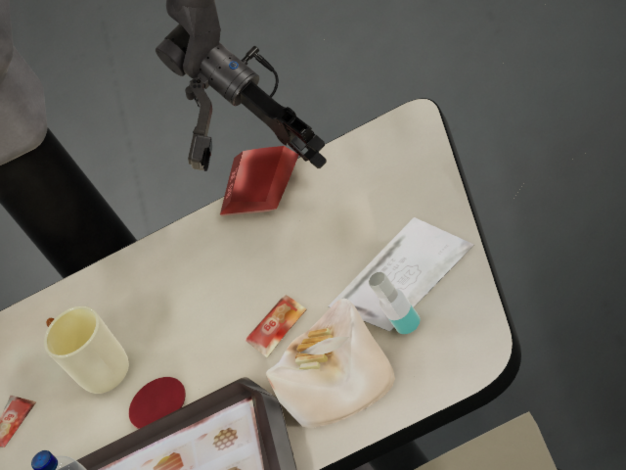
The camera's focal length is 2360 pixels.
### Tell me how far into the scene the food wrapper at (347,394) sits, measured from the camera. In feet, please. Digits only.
10.4

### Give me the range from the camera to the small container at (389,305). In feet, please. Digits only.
10.4

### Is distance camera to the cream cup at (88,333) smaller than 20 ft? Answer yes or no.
Yes

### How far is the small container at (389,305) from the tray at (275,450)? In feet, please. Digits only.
0.8

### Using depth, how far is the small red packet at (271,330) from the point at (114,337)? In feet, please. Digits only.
0.8

